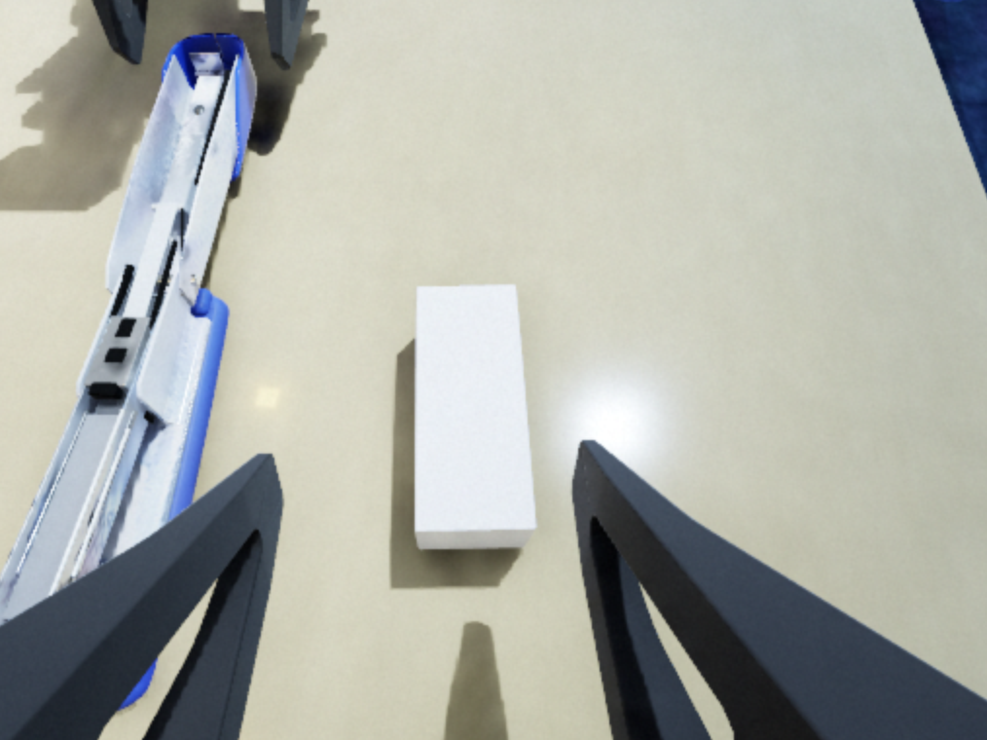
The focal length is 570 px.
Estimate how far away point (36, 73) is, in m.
0.258
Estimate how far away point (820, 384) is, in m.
0.186
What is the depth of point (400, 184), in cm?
22.6
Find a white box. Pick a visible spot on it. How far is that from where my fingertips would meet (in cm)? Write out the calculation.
Where the fingertips would meet: pixel (425, 471), depth ≈ 11.5 cm
White box: pixel (462, 382), depth ≈ 15.9 cm
Forward = object depth − fingertip depth = 15.9 − 11.5 = 4.4 cm
Right of the fingertips ≈ 0.9 cm
Down from the fingertips ≈ -1.8 cm
Straight-line distance = √(forward² + right² + down²) = √(4.4² + 0.9² + (-1.8)²) = 4.8 cm
